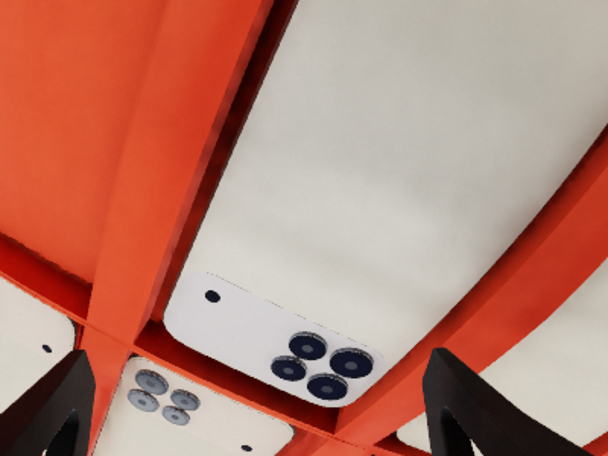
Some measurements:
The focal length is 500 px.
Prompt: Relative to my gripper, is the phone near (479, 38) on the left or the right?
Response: right

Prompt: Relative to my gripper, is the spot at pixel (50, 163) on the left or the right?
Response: left

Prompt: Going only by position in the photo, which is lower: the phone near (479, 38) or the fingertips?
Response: the fingertips

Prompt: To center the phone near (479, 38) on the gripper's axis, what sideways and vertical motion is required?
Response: 0.047 m right, 0.076 m up

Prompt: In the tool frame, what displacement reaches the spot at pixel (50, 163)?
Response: 0.069 m left, 0.024 m up, 0.064 m forward

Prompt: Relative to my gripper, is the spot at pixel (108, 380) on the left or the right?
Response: left

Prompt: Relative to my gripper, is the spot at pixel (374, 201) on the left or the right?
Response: right

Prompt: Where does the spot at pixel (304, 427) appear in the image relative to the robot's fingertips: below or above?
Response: below

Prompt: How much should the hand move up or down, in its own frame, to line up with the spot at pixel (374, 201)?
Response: 0.031 m up

